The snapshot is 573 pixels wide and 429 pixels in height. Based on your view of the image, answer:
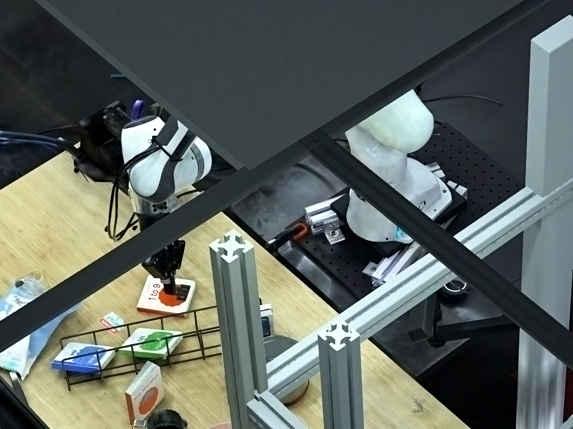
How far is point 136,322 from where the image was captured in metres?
4.278

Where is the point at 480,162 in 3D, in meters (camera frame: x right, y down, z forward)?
(0.412, -0.111, 4.628)

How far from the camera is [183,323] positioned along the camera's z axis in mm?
4339

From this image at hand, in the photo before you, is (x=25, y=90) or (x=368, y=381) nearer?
(x=368, y=381)

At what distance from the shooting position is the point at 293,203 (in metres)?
4.602

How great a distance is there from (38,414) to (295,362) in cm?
113.9

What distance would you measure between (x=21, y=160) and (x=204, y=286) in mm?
1452

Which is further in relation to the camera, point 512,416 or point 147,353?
point 512,416

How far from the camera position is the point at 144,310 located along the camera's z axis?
436.0 centimetres

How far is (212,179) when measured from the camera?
5.639m

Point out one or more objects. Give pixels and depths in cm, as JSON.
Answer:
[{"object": "black rack", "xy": [157, 339], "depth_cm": 417.2}, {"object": "white book", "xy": [137, 399], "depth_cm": 412.5}]

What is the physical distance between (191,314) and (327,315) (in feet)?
0.891

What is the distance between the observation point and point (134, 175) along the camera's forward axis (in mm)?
4064

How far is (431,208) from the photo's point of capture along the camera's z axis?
4.464 m

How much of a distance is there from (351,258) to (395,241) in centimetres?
10.9

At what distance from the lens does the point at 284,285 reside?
14.409 feet

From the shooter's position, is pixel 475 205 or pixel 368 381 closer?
pixel 368 381

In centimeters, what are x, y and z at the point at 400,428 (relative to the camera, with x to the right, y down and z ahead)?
(21.7, 40.5, 413.7)
